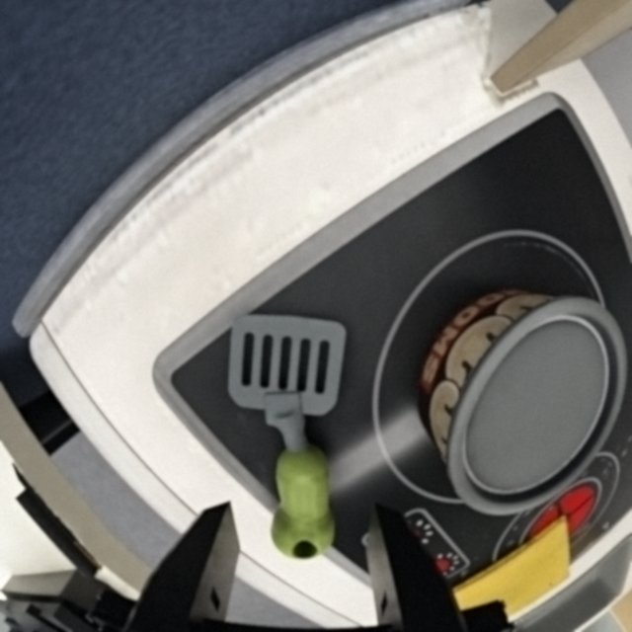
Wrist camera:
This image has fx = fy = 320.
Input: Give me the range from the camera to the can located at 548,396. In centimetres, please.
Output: 6.9
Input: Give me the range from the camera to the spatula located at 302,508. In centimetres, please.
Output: 8.9
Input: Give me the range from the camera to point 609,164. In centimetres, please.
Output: 8.6
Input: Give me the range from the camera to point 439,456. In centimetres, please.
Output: 10.5
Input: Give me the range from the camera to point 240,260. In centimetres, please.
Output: 9.3
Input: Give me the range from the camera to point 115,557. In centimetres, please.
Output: 13.5
